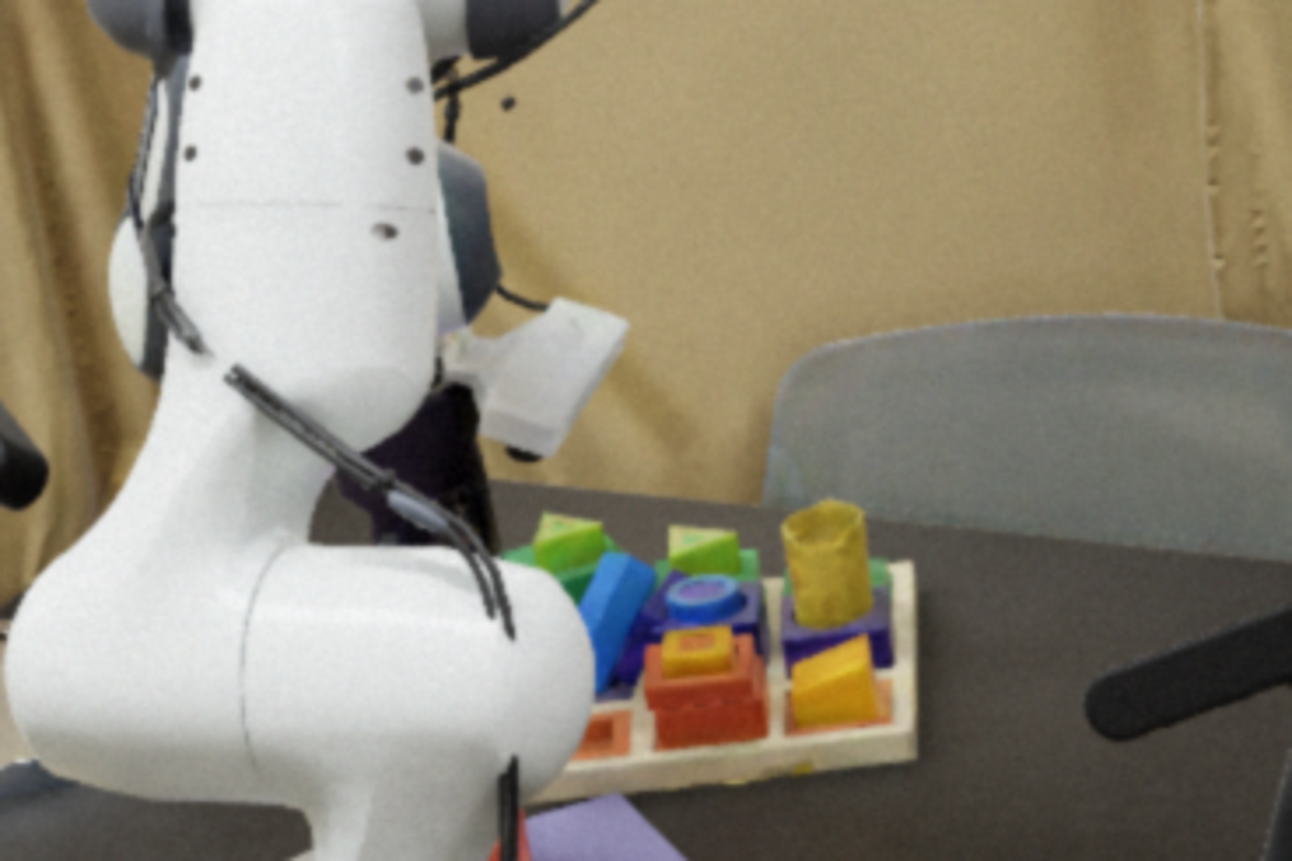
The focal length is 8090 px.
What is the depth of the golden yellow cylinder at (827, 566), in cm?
430.2
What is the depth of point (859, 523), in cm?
415.3
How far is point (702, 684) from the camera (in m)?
4.101
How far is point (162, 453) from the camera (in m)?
3.353
